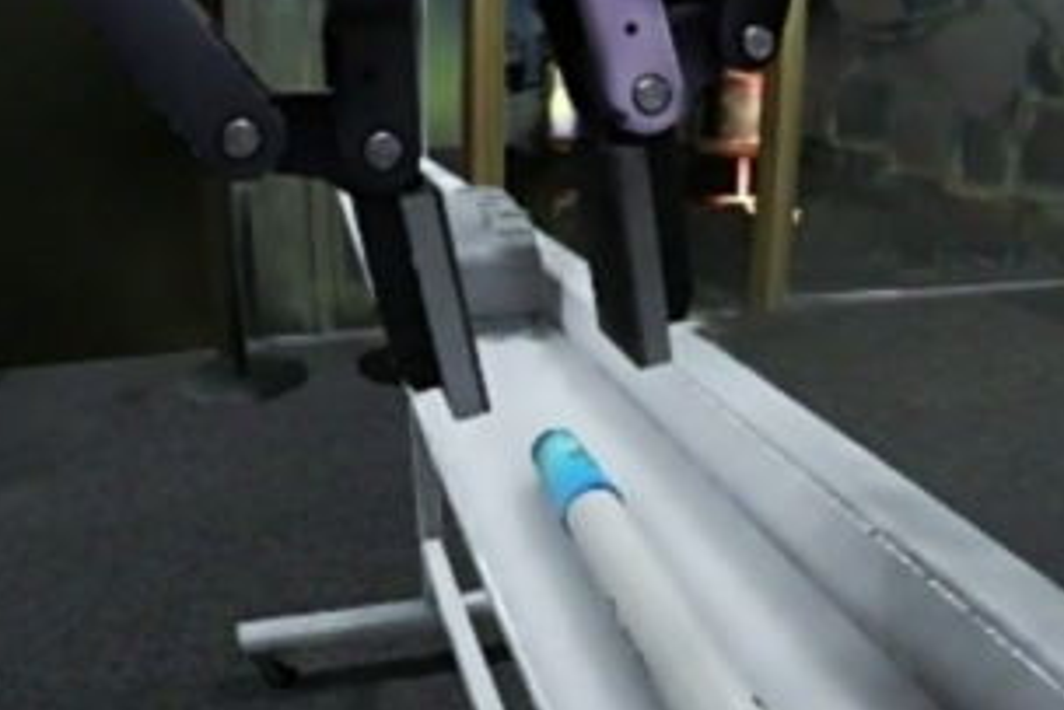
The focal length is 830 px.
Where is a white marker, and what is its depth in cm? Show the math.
Location: (628, 582)
Edges: (654, 686), (719, 643)
Span in pixels = √((719 − 654)² + (686 − 643)²) = 78 px
Real span ≈ 1.4 cm
Depth = focal length × real span / span in pixels = 830 × 1.4 / 78 = 14.9 cm
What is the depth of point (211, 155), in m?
0.104
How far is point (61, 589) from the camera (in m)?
1.159
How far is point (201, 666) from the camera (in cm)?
103.7
